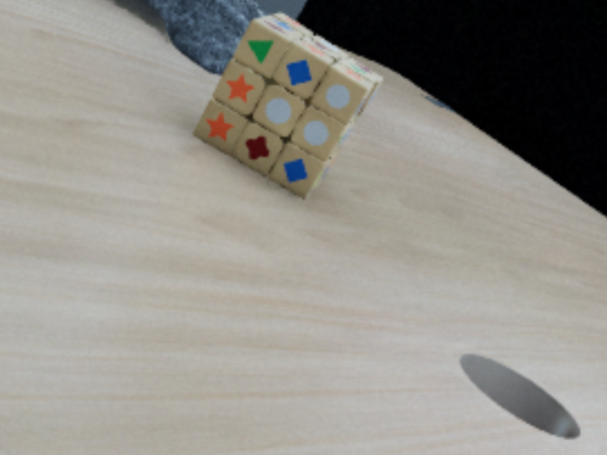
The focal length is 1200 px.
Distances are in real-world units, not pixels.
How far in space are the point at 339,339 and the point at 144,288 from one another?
0.243 ft

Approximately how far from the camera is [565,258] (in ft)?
2.378

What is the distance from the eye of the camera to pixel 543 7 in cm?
217.8

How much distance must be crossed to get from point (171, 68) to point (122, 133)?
162 mm

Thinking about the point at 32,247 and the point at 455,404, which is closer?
the point at 32,247

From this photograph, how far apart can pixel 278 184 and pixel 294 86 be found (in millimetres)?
44

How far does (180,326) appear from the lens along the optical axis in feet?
1.072

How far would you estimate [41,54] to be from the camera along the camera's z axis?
511 millimetres

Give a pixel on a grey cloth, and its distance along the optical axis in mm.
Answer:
(195, 28), 690 mm

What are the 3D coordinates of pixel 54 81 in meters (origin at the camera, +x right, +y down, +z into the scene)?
(-0.098, -0.058, 0.484)

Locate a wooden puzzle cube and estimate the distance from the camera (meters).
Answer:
[310, 99], 0.511 meters

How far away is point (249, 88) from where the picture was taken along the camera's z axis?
0.511 metres

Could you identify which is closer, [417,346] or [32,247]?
[32,247]

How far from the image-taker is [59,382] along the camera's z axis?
0.265 m

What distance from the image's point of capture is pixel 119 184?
0.410 m

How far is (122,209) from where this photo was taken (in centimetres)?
38.8

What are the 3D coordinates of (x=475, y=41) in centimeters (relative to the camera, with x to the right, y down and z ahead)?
(32.6, -35.1, 226.5)

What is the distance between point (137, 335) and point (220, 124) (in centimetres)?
22.1
